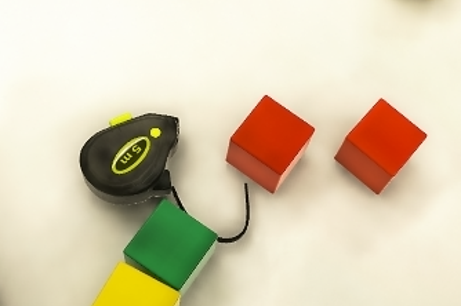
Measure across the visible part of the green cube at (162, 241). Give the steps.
Actual span: about 5.5 cm
Endpoints: (141, 227), (201, 268)
Apparent span = sqrt((201 - 141)^2 + (268 - 227)^2) = 73 px
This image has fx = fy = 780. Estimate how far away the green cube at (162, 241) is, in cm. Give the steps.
Distance from the camera = focal length * actual span / apparent span = 780 * 5.5 / 73 = 58.8 cm
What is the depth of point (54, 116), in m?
0.645
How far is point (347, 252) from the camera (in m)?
0.639
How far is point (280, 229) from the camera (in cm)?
63.8
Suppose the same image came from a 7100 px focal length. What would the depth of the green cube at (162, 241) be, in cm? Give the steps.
Distance from the camera = focal length * actual span / apparent span = 7100 * 5.5 / 73 = 534.9 cm
